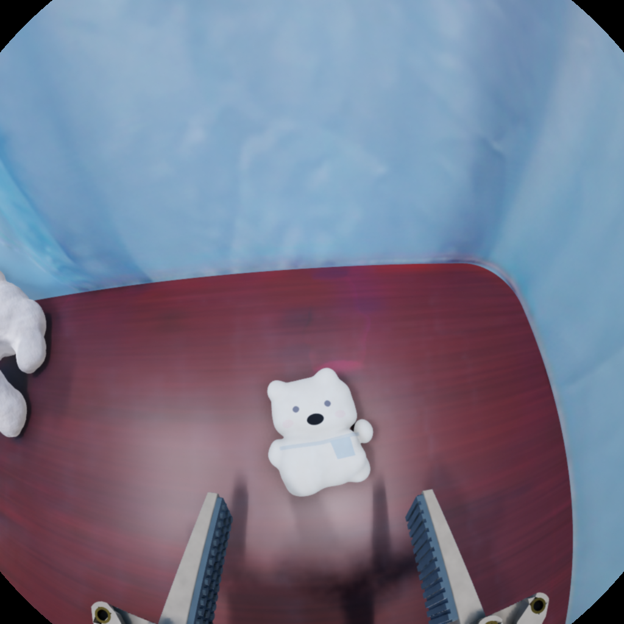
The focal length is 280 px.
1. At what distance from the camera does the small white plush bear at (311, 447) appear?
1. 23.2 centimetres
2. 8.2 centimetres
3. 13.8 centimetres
3
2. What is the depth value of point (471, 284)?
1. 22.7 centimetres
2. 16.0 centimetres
1
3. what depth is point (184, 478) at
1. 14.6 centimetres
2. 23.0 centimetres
1
